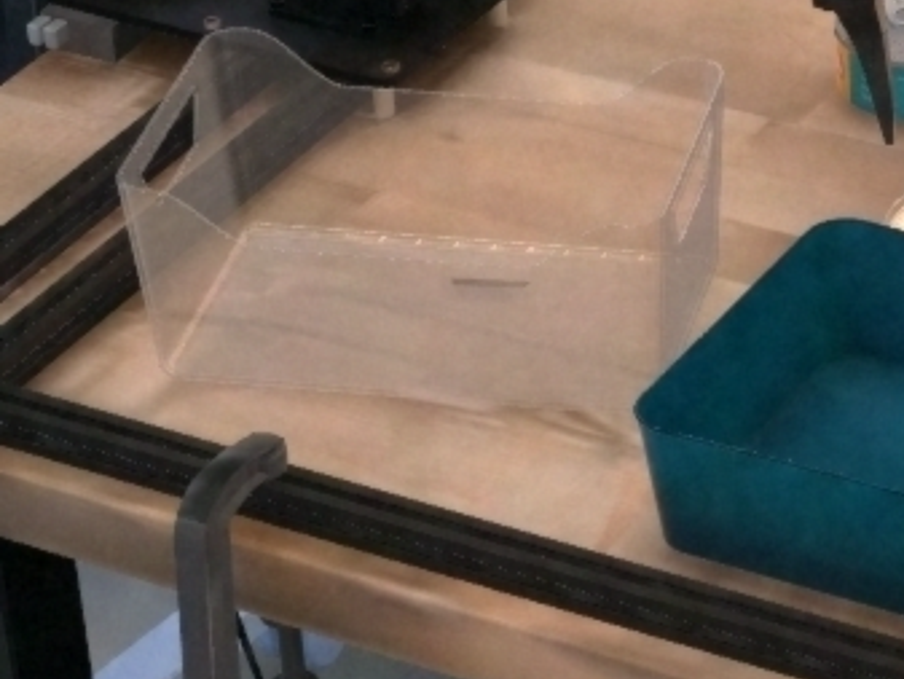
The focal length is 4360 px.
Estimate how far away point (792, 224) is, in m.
2.060
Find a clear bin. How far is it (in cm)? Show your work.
Position in the image: (315, 280)
Edges: (121, 200), (718, 240)
Span in pixels = sqrt((718 - 121)**2 + (240 - 200)**2) = 598 px
True span ~ 26.7 cm
Distance = focal length * true span / span in pixels = 4360 * 26.7 / 598 = 194.7 cm
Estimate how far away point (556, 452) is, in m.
1.905
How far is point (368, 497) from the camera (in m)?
1.845
